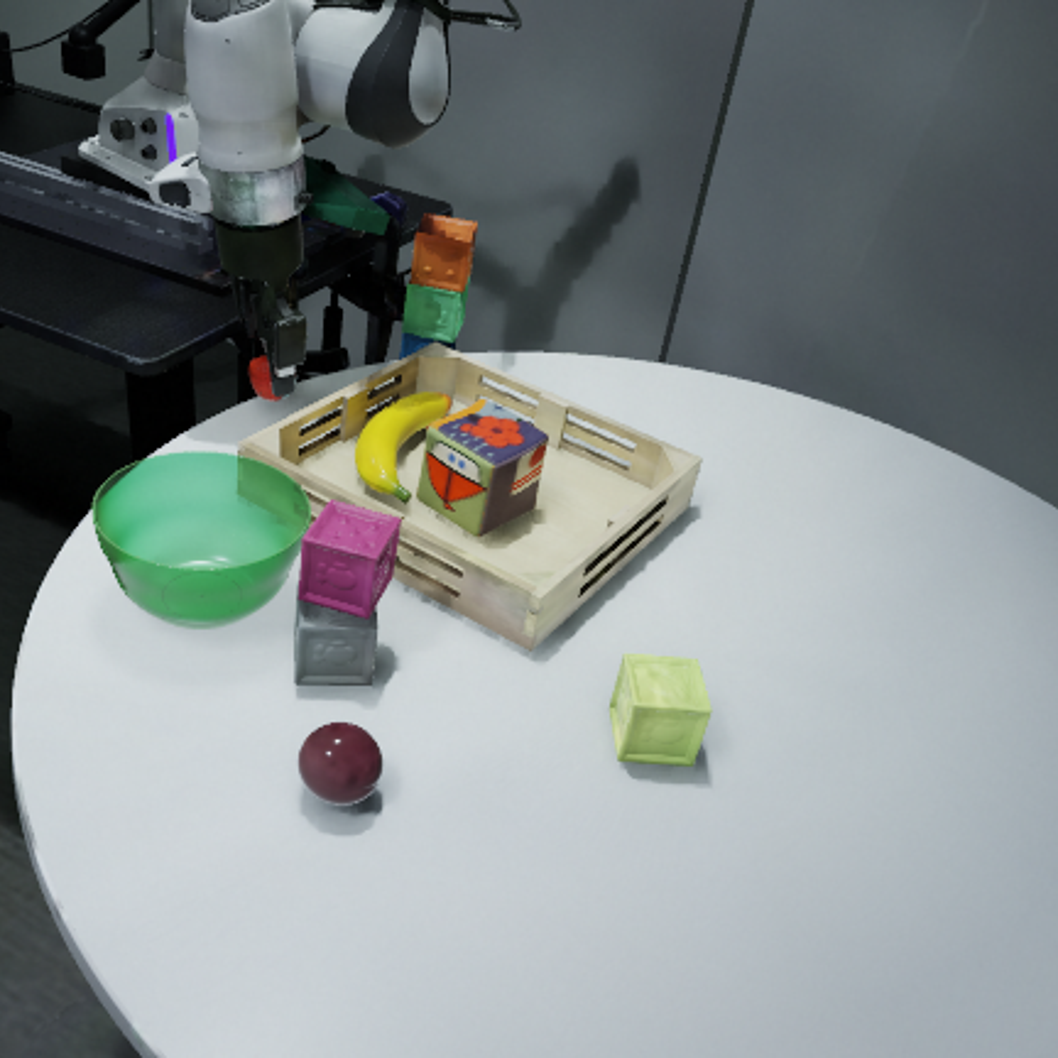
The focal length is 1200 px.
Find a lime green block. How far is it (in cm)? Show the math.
Pixel: (652, 704)
Opposite edges: (657, 763), (664, 656)
Size in pixels = √((664 − 657)² + (763 − 656)²) = 107 px
Real size ≈ 7.4 cm
Distance = focal length × real size ÷ size in pixels = 1200 × 7.4 ÷ 107 = 83.0 cm
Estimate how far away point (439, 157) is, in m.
2.346
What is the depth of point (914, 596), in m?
1.044
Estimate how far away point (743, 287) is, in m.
2.177
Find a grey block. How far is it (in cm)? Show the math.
Pixel: (324, 635)
Opposite edges: (294, 634), (377, 634)
Size in pixels = 377 − 294 = 83 px
Real size ≈ 5.6 cm
Distance = focal length × real size ÷ size in pixels = 1200 × 5.6 ÷ 83 = 81.0 cm
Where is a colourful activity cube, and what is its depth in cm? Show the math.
Pixel: (464, 459)
Opposite edges: (467, 533), (493, 404)
Size in pixels = √((493 − 467)² + (533 − 404)²) = 132 px
Real size ≈ 11.5 cm
Distance = focal length × real size ÷ size in pixels = 1200 × 11.5 ÷ 132 = 104.5 cm
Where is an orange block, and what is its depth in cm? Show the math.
Pixel: (444, 236)
Opposite edges: (436, 288), (449, 218)
Size in pixels = √((449 − 436)² + (288 − 218)²) = 71 px
Real size ≈ 7.3 cm
Distance = focal length × real size ÷ size in pixels = 1200 × 7.3 ÷ 71 = 123.4 cm
